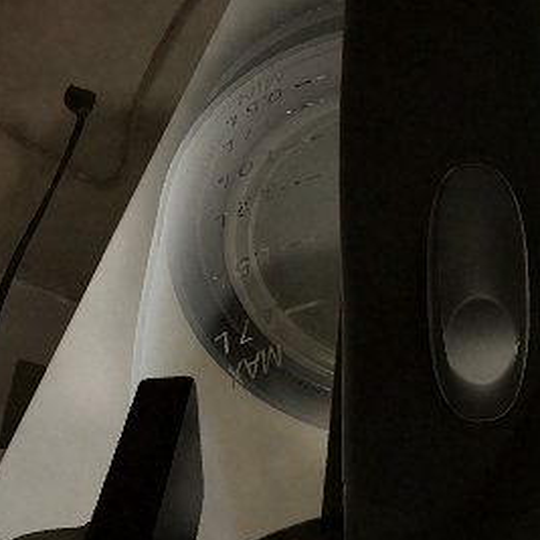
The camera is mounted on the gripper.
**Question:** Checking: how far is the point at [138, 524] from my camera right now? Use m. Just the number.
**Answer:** 0.124

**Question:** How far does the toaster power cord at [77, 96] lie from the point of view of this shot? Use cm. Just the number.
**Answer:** 75.7

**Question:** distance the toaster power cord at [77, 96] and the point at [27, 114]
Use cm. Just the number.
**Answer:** 49.9

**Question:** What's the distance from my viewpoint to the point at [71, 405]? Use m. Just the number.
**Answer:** 0.430

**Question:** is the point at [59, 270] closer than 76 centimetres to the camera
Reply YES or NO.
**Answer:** NO

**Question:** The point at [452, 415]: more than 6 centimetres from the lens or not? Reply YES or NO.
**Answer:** YES

